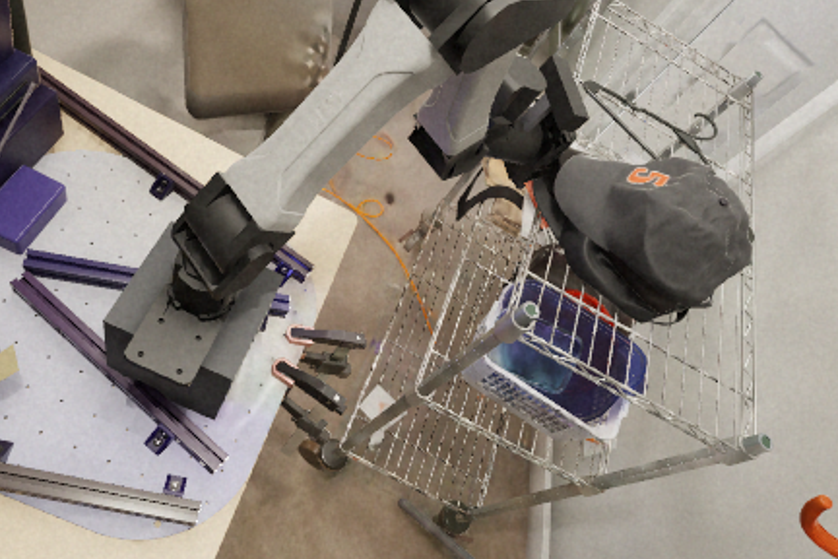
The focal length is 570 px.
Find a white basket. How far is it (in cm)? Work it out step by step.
Location: (522, 410)
Edge pixels: (465, 381), (618, 428)
Apparent size = sqrt((618 - 465)**2 + (428 - 381)**2) = 160 px
Real size ~ 26.7 cm
Distance = focal length * real size / apparent size = 570 * 26.7 / 160 = 95.1 cm
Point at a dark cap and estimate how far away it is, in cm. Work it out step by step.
Location: (575, 253)
Edge pixels: (539, 209), (669, 325)
Apparent size = sqrt((669 - 539)**2 + (325 - 209)**2) = 174 px
Real size ~ 25.0 cm
Distance = focal length * real size / apparent size = 570 * 25.0 / 174 = 81.9 cm
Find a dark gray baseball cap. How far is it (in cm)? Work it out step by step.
Location: (677, 237)
Edge pixels: (588, 155), (738, 271)
Apparent size = sqrt((738 - 588)**2 + (271 - 155)**2) = 190 px
Real size ~ 25.6 cm
Distance = focal length * real size / apparent size = 570 * 25.6 / 190 = 76.8 cm
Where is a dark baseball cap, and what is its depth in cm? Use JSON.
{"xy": [623, 270], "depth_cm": 77.7}
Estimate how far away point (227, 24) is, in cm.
131.2
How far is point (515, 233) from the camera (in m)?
1.24
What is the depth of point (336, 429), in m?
1.65
